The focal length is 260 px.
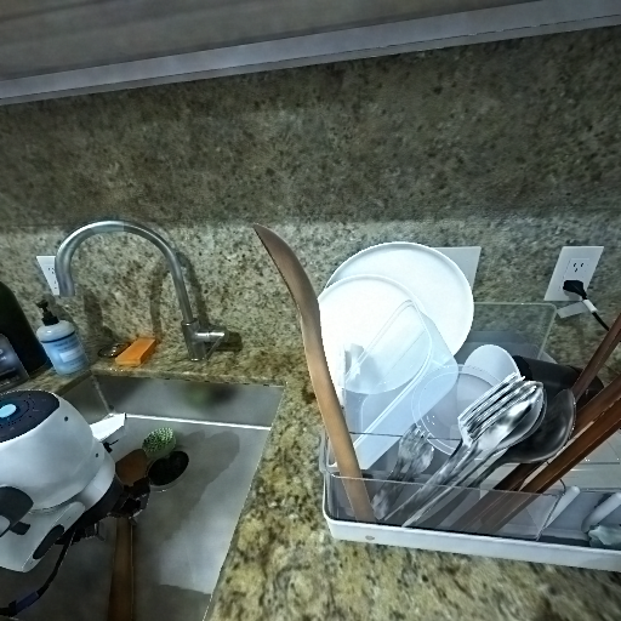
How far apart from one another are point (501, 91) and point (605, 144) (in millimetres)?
198

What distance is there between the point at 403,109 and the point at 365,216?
0.605ft

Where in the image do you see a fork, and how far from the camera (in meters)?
(467, 437), 0.224 meters

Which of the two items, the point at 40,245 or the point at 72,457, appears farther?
the point at 40,245

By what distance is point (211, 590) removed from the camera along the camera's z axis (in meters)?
0.397

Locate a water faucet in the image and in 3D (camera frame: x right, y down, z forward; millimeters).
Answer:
(140, 229), at (-346, -164, 534)

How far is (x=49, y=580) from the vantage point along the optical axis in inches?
12.04

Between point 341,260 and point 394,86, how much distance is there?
312 millimetres

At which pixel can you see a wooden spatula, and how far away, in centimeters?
(120,570), 41.6 centimeters

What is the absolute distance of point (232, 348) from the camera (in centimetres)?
72.7

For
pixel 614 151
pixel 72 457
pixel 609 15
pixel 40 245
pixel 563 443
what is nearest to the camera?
pixel 563 443

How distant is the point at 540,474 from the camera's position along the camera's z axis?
0.224 m

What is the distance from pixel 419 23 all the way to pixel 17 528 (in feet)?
2.855

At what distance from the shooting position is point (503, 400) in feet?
0.696

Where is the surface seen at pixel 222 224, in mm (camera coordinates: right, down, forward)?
(-199, -194, 596)

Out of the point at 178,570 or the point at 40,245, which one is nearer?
the point at 178,570

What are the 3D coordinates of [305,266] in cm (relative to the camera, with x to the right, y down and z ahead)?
(-1.3, -10.2, 60.6)

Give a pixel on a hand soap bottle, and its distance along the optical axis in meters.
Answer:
(68, 351), 0.633 meters

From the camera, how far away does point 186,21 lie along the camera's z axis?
0.388 meters

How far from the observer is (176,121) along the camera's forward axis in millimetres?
525

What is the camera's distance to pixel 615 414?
19.1 cm

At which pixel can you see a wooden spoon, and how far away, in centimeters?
(313,329), 21.5 centimeters
